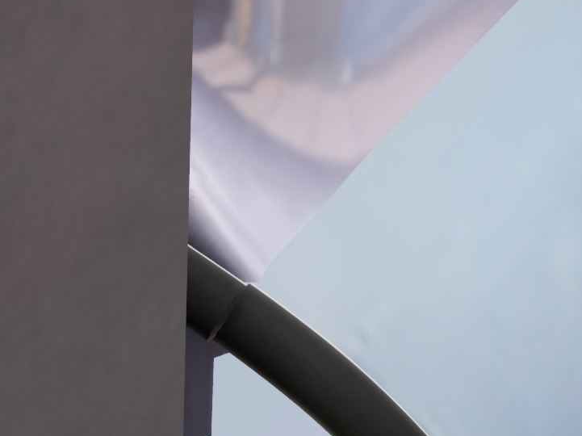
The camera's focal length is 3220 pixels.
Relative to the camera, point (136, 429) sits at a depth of 59.8 centimetres.
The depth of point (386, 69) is 69.6 centimetres.
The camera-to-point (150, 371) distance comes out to 59.2 centimetres.
